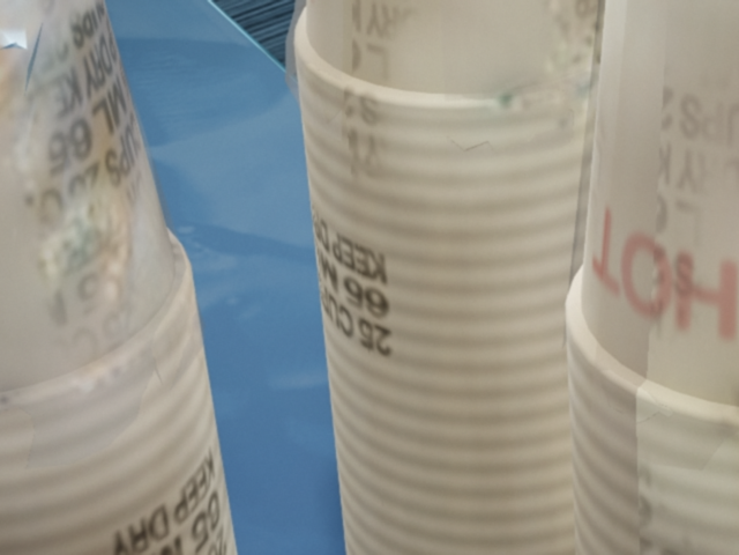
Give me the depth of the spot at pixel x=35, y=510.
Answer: 37.3cm
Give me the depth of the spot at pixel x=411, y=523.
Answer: 45.6cm
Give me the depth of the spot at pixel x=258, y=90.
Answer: 69.7cm
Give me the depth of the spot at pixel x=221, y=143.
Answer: 67.5cm
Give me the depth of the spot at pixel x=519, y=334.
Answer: 43.2cm
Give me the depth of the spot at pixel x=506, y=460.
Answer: 44.4cm
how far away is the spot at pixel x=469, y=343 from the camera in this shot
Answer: 43.3cm
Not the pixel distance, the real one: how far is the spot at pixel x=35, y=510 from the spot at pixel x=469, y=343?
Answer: 8.6cm
